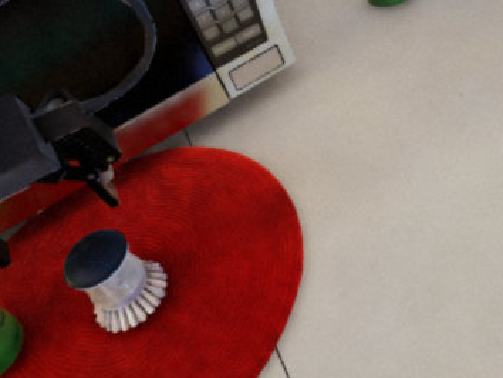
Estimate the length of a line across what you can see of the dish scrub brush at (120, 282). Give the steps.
True size ≈ 8.6 cm
Edges: (84, 237), (146, 316)
Size in the image = √((146 - 84)² + (316 - 237)²) = 100 px
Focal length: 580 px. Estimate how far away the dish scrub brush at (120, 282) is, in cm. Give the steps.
Depth = focal length · true size / size in the image = 580 · 8.6 / 100 = 49.9 cm
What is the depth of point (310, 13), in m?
0.79
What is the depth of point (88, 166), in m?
0.40
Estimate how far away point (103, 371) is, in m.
0.48
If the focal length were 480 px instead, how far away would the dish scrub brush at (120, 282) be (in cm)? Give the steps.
Depth = focal length · true size / size in the image = 480 · 8.6 / 100 = 41.3 cm
